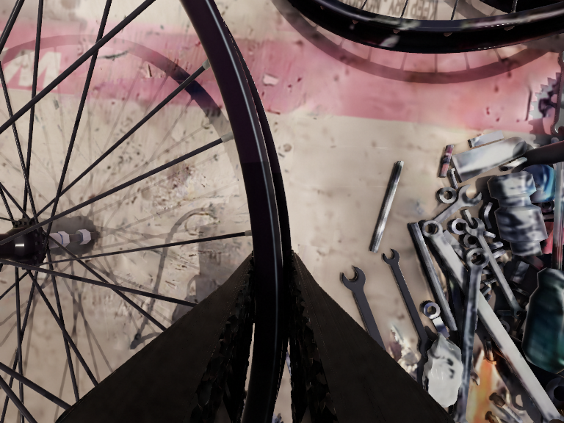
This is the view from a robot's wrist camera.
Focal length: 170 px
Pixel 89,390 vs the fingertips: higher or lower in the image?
Lower
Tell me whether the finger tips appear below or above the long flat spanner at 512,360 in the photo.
Above
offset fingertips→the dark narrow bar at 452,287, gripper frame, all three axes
8.6 inches to the right; 4.5 inches down; 2.5 inches forward
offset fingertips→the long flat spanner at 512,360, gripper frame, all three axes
10.6 inches to the right; 6.7 inches down; 0.4 inches forward
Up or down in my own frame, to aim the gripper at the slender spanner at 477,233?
Down
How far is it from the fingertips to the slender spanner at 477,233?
Roughly 10.5 inches
